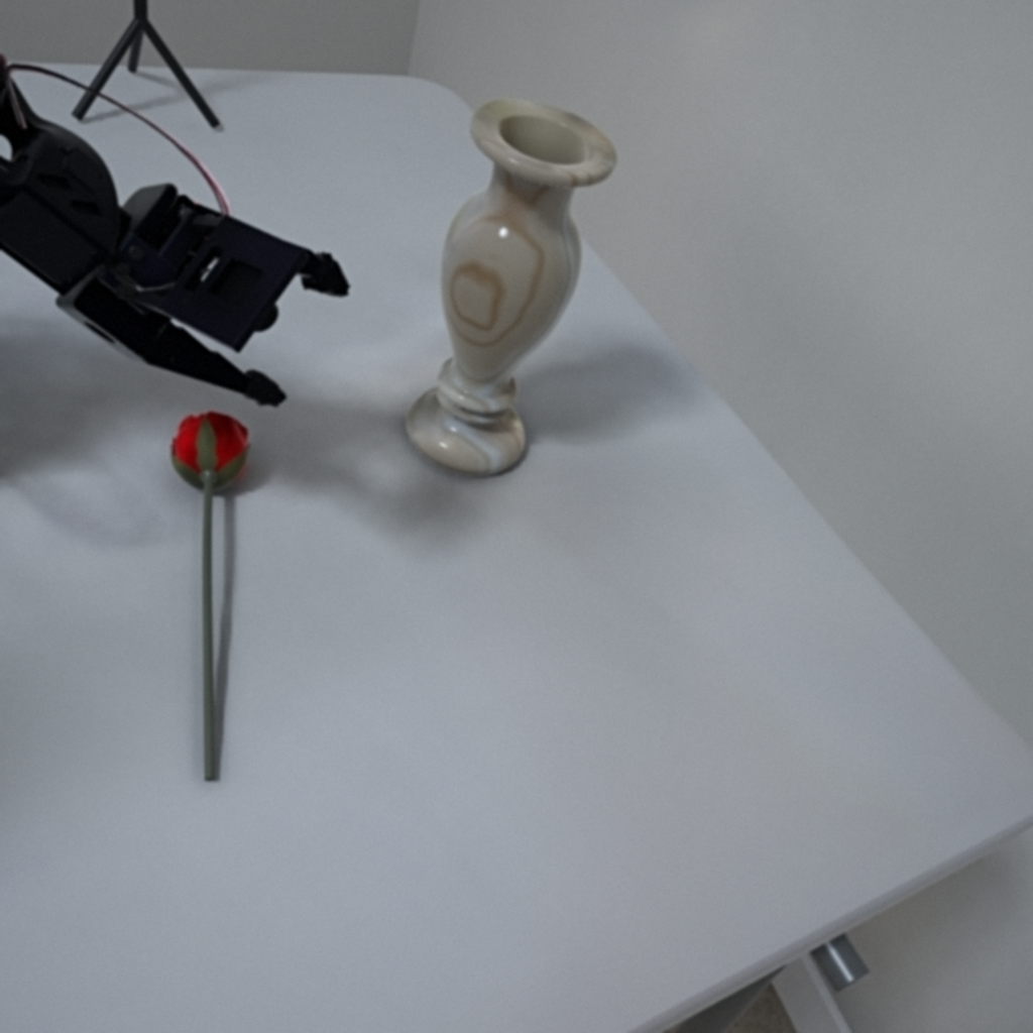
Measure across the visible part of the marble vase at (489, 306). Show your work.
True size ~ 20.7 cm
Edges: (437, 465), (555, 107)
Size in the image = sqrt((555 - 437)**2 + (465 - 107)**2) = 377 px
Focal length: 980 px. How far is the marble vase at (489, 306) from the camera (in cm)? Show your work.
Depth = focal length * true size / size in the image = 980 * 20.7 / 377 = 53.8 cm
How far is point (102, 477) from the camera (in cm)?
51.8
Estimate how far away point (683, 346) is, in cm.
127.4
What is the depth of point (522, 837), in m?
0.438
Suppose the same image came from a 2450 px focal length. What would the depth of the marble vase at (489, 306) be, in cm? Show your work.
Depth = focal length * true size / size in the image = 2450 * 20.7 / 377 = 134.5 cm
